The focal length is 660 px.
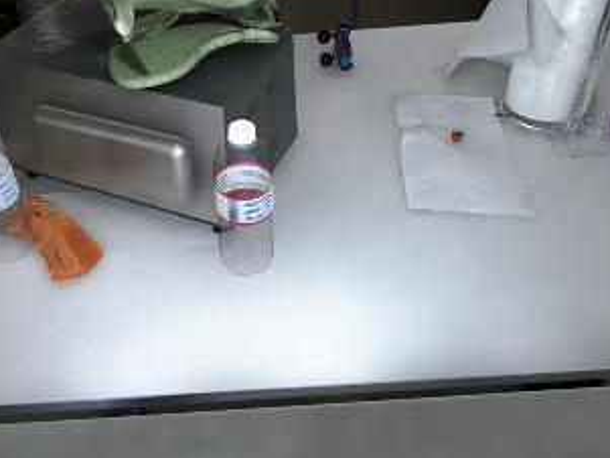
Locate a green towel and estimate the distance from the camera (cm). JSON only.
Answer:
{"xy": [159, 61], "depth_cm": 73.3}

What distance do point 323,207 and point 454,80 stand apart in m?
0.401

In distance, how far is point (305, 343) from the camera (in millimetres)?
721

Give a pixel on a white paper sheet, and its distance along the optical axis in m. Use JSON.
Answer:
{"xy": [489, 175], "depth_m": 0.946}

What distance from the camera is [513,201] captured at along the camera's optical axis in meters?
0.905

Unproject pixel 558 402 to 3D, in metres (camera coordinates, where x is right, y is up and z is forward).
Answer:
(0.223, -0.156, 0.649)

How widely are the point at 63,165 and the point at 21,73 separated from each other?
0.407 feet

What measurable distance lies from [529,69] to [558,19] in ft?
0.273

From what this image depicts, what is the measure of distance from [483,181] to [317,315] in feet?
1.086

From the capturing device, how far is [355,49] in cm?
122.0

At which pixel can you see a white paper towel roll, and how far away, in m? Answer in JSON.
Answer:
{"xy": [550, 53], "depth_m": 0.957}

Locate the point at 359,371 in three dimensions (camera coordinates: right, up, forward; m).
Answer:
(0.050, -0.145, 0.698)

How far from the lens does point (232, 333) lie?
72.6cm

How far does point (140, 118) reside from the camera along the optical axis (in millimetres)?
753

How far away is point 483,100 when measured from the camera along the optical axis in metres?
1.082

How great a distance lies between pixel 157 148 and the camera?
2.413ft

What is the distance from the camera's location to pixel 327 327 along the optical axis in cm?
73.9
